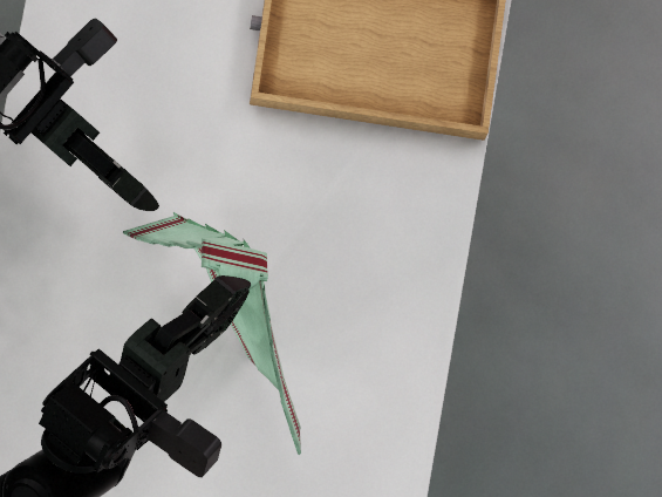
distance camera the hand towel at <227, 253>
Options: 819 cm | 407 cm | 202 cm | 100 cm
Answer: 407 cm
Find the distance between the surface at <74, 1> and the camera.
Options: 199 cm | 464 cm | 304 cm | 130 cm
Answer: 464 cm
how far is the wooden container at <381, 68> from the hand towel at <227, 253> in real life
Options: 37 cm | 65 cm | 12 cm | 21 cm
Answer: 65 cm
How far does the surface at <346, 400> lie from the point of view of this shot?
Options: 887 cm | 457 cm | 1722 cm
Answer: 457 cm
The surface at <458, 457> further away than the wooden container at <381, 68>?
Options: Yes | No
Answer: Yes
how far the surface at <458, 457> from the surface at <516, 426>
Options: 7 cm | 10 cm
Answer: 10 cm
Where along the depth axis is the surface at <516, 426>, counting from the camera?
Options: 292 cm | 997 cm | 539 cm
Answer: 539 cm
Along the camera's optical axis, how much farther is the surface at <633, 41> than the surface at <116, 308>?
Options: 177 cm | 27 cm | 95 cm | 51 cm
Answer: 95 cm
